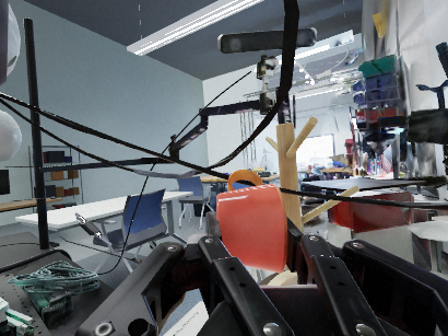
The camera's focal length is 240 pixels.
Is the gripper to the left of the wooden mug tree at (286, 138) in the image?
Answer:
yes
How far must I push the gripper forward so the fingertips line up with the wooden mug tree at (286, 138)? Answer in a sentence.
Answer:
Counting only the direction the gripper points, the wooden mug tree at (286, 138) is ahead of the jaw tips by 6.1in.
